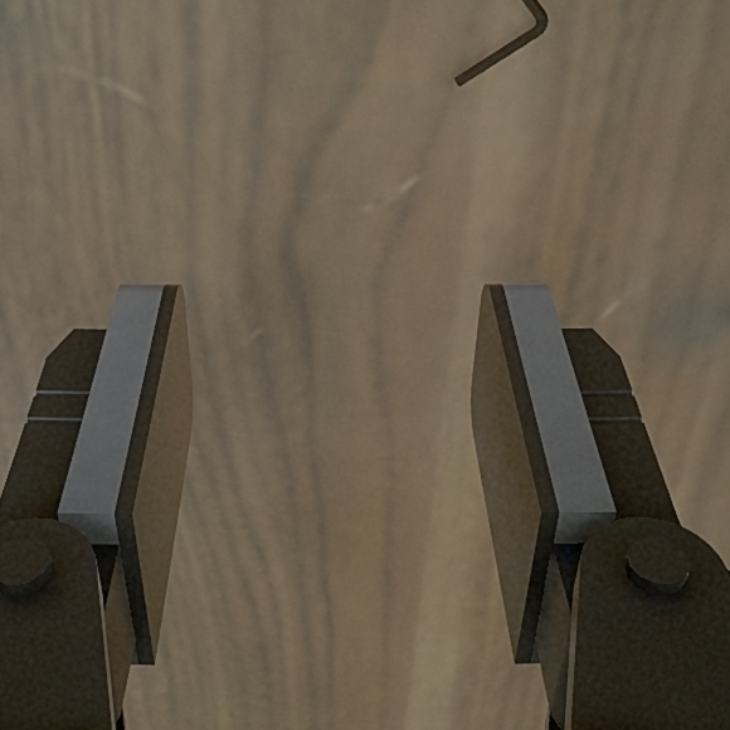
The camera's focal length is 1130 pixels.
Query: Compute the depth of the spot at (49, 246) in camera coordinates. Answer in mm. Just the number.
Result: 221
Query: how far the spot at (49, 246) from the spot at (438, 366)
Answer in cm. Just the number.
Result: 8.5
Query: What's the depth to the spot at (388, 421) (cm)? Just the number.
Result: 25.5
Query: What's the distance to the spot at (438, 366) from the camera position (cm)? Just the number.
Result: 24.4
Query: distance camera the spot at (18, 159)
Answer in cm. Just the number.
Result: 20.7
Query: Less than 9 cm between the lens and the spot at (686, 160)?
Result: Nope.
